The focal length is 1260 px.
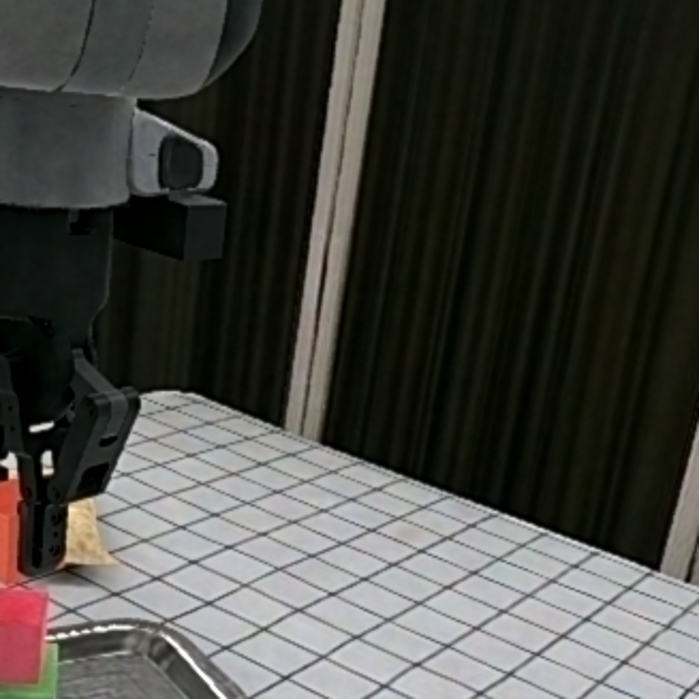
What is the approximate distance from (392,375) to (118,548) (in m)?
0.69

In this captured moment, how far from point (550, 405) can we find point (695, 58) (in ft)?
1.27

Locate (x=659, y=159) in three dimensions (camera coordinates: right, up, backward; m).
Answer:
(0.314, 0.190, -1.297)

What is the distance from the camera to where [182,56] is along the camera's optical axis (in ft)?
1.45

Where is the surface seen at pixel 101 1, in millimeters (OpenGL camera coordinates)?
(-77, 107, -416)

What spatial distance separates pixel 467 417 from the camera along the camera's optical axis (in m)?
1.48

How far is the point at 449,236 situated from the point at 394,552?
23.26 inches

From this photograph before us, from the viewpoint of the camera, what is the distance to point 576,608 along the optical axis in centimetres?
89.7

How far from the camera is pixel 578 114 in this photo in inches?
52.99

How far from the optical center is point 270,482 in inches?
41.35

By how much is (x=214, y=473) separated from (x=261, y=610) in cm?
24.0

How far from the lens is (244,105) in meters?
1.48

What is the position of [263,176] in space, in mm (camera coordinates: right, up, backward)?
(-98, 196, -1506)

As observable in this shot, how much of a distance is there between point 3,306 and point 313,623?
1.210ft

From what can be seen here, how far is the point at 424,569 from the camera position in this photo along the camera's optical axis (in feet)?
3.04

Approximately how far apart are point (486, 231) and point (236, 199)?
29.5 centimetres

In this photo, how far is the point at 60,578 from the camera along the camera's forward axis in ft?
2.74

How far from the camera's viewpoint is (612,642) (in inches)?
33.55
